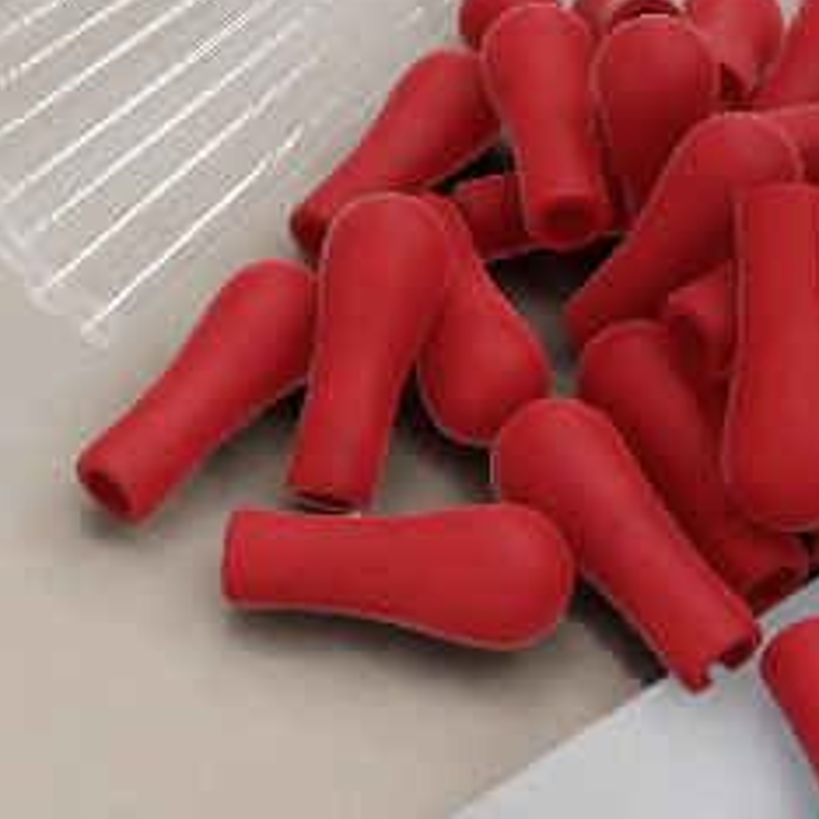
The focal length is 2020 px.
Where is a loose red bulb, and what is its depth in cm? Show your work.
Location: (285, 565)
Endpoints: (220, 577), (574, 577)
Apparent span = 574 - 220 = 354 px
Actual span ~ 3.8 cm
Depth = focal length * actual span / apparent span = 2020 * 3.8 / 354 = 21.7 cm
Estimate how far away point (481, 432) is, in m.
0.234
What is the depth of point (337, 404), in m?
0.228
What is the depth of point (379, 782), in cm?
20.9
